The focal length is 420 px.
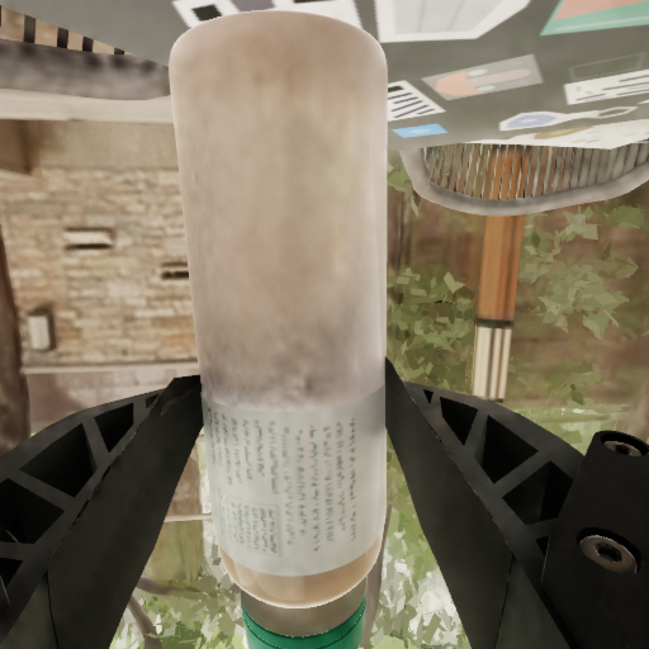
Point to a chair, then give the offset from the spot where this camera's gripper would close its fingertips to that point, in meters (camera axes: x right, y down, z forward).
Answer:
(605, 176), offset (0.600, -0.325, 0.750)

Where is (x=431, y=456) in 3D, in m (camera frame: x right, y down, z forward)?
(0.021, 0.025, 0.080)

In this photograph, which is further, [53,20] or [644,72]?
[644,72]

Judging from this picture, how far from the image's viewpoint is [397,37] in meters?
0.15

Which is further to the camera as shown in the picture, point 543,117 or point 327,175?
point 543,117

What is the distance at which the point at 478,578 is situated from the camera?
61mm

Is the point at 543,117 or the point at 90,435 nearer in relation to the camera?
the point at 90,435

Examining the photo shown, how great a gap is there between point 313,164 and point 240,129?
0.053ft

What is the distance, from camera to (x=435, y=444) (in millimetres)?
78

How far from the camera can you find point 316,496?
0.330 feet

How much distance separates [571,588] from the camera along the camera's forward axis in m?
0.04

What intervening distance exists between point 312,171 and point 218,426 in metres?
0.06

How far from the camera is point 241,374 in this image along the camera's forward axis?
9.6 cm

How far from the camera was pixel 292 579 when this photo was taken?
10.5 centimetres

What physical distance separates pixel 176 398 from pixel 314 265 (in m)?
0.04

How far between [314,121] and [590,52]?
15.6 centimetres

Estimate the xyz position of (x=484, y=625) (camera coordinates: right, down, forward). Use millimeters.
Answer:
(23, 43, 60)

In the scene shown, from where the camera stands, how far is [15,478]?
65mm
